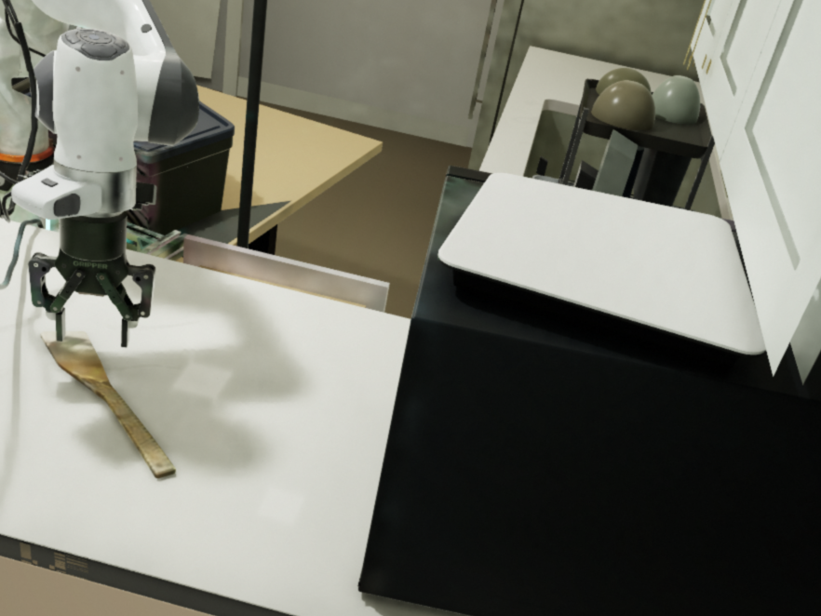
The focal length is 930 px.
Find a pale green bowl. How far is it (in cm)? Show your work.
Pixel: (670, 99)
Edges: (675, 75), (675, 122)
Span in pixels = 122 - 75 = 47 px
True span ≈ 8.6 cm
Depth = focal length · true span / span in pixels = 930 · 8.6 / 47 = 170.2 cm
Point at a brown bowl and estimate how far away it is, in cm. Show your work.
Pixel: (639, 108)
Edges: (598, 97), (655, 111)
Span in pixels = √((655 - 598)² + (111 - 97)²) = 59 px
True span ≈ 10.1 cm
Depth = focal length · true span / span in pixels = 930 · 10.1 / 59 = 159.2 cm
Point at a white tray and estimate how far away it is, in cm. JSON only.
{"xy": [552, 231], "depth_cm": 85.6}
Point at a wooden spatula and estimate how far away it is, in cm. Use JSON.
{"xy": [87, 368], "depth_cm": 117.2}
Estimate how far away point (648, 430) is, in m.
0.77
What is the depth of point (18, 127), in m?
1.63
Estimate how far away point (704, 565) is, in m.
0.85
